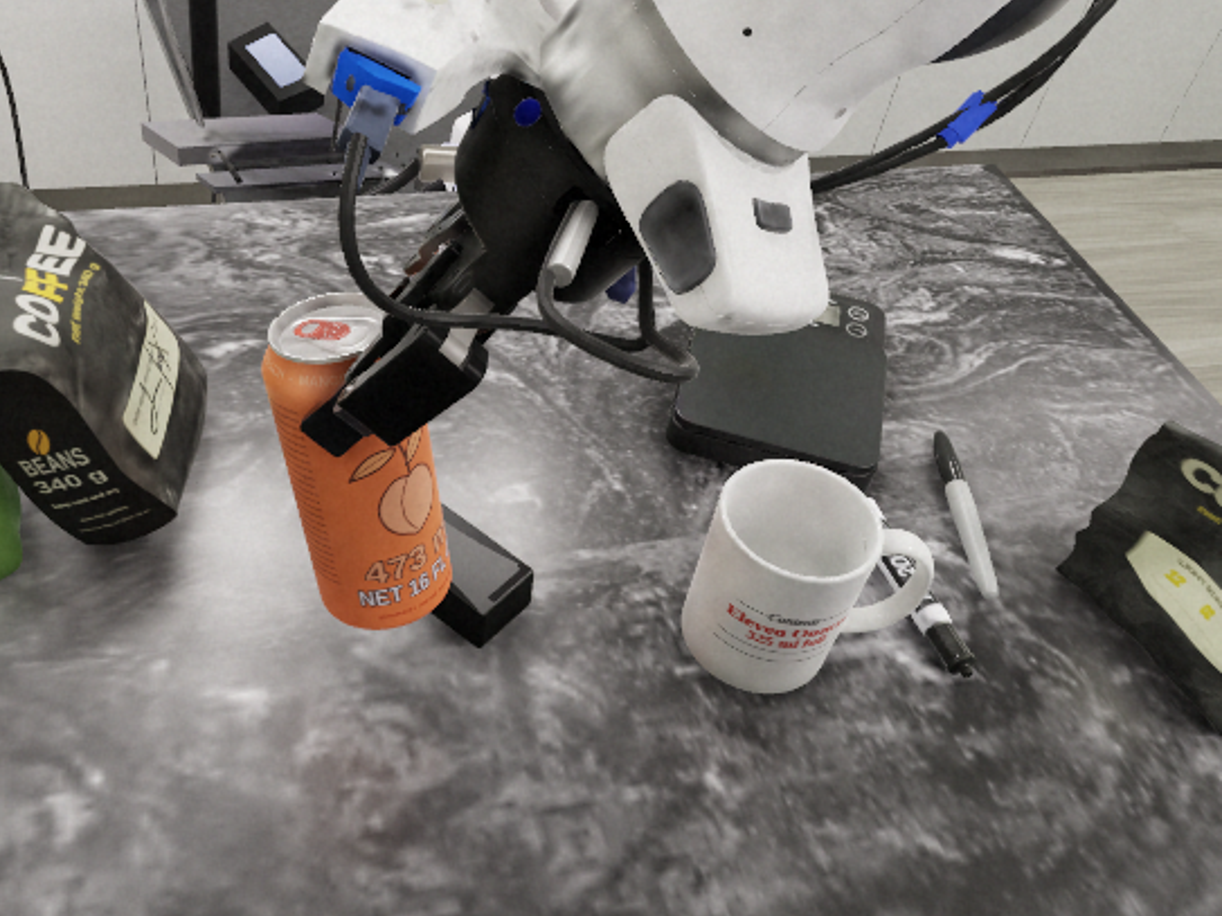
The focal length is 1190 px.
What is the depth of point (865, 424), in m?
0.742
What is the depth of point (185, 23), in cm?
153.2
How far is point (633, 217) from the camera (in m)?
0.372
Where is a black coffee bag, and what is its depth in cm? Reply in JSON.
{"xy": [52, 302], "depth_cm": 58.4}
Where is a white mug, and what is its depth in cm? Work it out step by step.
Position in the image: (813, 521)
Endpoints: (715, 676), (862, 493)
Size in pixels = sqrt((862 - 715)**2 + (676 - 493)**2) = 235 px
Physical size ~ 12.1 cm
Distance from the camera = focal length * physical size / size in pixels = 1190 * 12.1 / 235 = 61.3 cm
